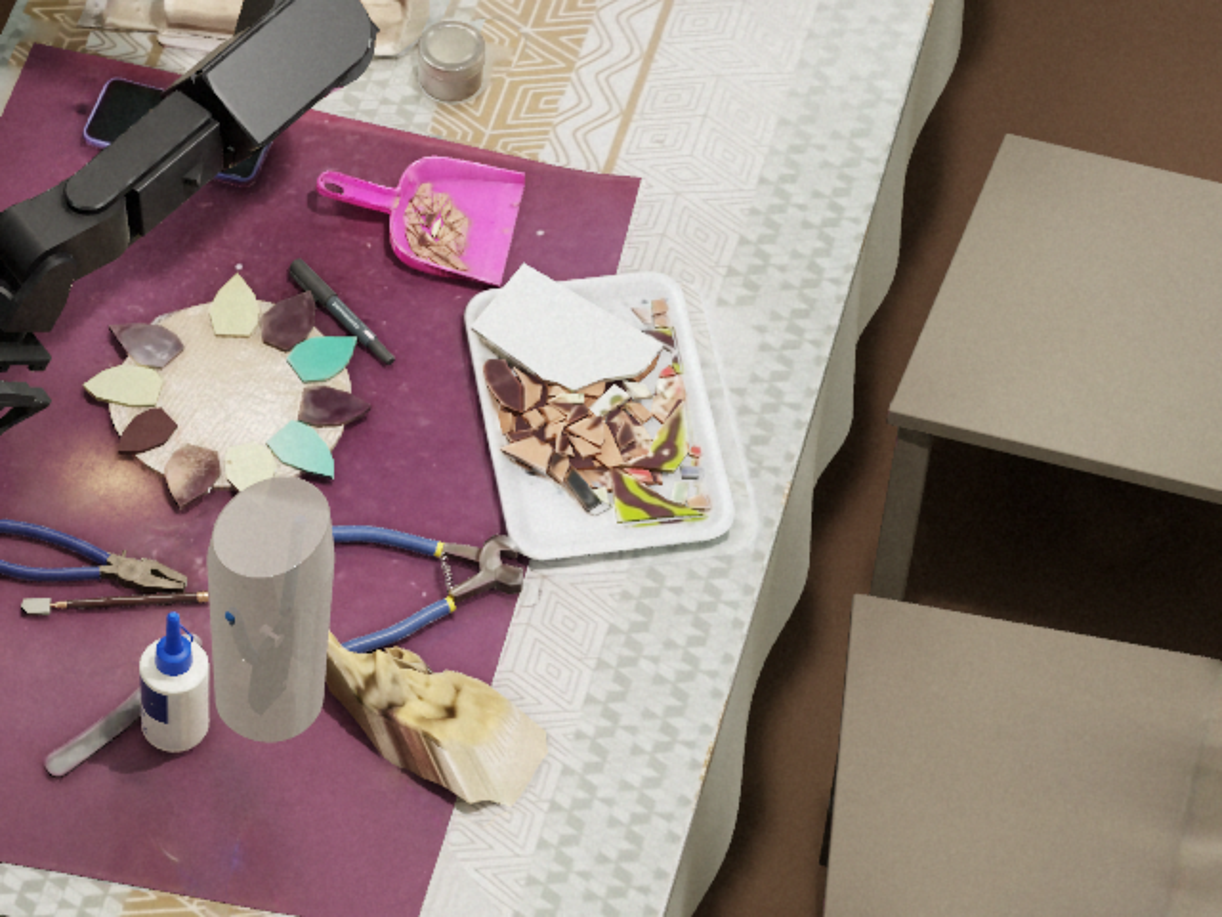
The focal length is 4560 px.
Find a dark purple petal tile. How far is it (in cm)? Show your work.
Position in the image: (329, 411)
Endpoints: (300, 406), (369, 406)
Size in pixels = 369 - 300 = 69 px
Real size: about 6.1 cm
Distance = focal length * real size / size in pixels = 4560 * 6.1 / 69 = 403.1 cm
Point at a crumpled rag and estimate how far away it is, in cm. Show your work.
Position in the image: (449, 709)
Endpoints: (399, 767), (449, 670)
Size in pixels = sqrt((449 - 399)^2 + (767 - 670)^2) = 109 px
Real size: about 9.6 cm
Distance = focal length * real size / size in pixels = 4560 * 9.6 / 109 = 401.6 cm
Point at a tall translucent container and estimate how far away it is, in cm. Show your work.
Position in the image: (283, 677)
Endpoints: (210, 609), (330, 609)
Size in pixels = 330 - 210 = 120 px
Real size: about 9.7 cm
Distance = focal length * real size / size in pixels = 4560 * 9.7 / 120 = 368.6 cm
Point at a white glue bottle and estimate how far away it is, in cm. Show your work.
Position in the image: (172, 698)
Endpoints: (141, 696), (208, 696)
Size in pixels = 208 - 141 = 67 px
Real size: about 5.5 cm
Distance = focal length * real size / size in pixels = 4560 * 5.5 / 67 = 374.3 cm
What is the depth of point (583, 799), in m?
3.799
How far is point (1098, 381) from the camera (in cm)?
448.6
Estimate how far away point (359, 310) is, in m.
4.089
